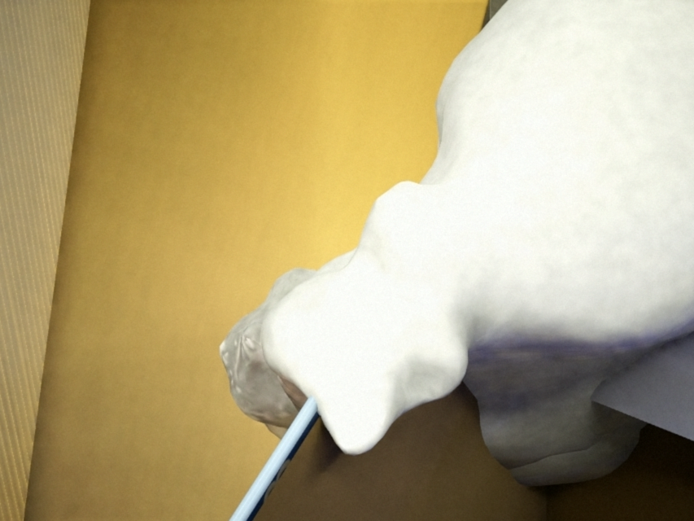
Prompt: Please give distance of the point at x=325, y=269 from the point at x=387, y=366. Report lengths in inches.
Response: 1.1

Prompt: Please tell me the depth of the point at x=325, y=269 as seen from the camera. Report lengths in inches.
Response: 15.4

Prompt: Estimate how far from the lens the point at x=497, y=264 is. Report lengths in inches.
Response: 15.0

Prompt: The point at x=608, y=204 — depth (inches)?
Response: 15.2

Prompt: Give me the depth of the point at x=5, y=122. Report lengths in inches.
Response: 23.1

